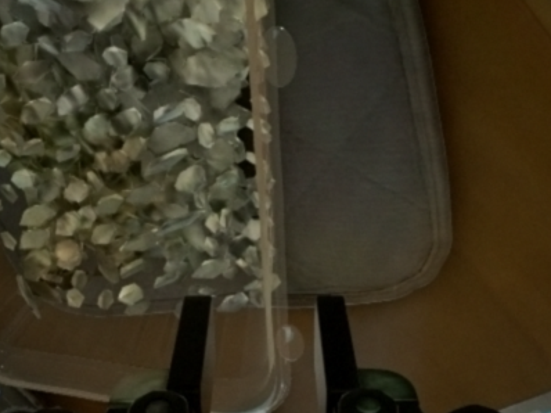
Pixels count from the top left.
* **TCP-closest pixel (316, 290) or pixel (346, 216):** pixel (346, 216)
* **pixel (416, 198) horizontal offset from tool tip:** right: 2.3 in
* **pixel (416, 198) distance from viewpoint:** 10.5 in
